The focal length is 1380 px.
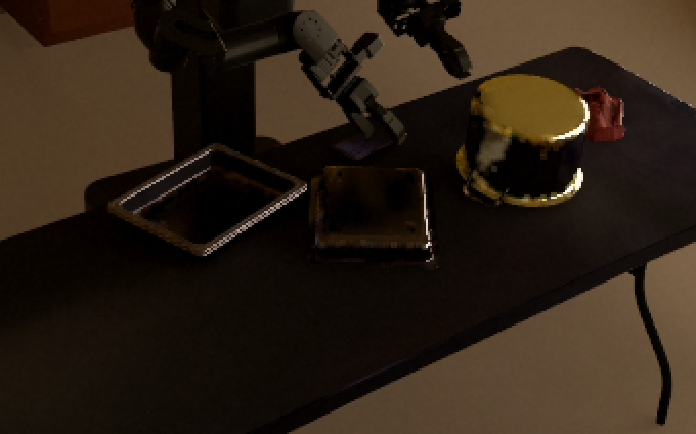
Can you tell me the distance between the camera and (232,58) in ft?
8.778

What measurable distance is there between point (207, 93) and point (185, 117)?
0.479ft

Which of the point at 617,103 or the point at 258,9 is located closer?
the point at 258,9

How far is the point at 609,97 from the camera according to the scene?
3.194 meters

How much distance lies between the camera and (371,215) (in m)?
2.734

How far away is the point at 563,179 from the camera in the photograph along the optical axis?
9.429ft

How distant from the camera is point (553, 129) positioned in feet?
9.173

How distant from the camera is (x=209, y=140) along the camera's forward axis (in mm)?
3335

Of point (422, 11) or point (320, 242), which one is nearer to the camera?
point (320, 242)

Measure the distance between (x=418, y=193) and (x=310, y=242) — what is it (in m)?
0.252

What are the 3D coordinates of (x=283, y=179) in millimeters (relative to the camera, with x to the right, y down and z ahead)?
(-133, -78, 2835)

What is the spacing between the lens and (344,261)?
8.809 feet

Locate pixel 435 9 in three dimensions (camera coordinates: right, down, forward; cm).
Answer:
(19.5, -46.7, 308.1)

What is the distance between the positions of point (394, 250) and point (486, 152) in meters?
0.332

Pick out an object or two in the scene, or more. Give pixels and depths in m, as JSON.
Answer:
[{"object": "large cooking pot", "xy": [545, 156], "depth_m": 2.810}, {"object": "metal pan", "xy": [224, 209], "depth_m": 2.816}]

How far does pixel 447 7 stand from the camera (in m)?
3.128

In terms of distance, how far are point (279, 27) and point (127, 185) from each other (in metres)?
1.005

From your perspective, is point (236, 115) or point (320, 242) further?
point (236, 115)
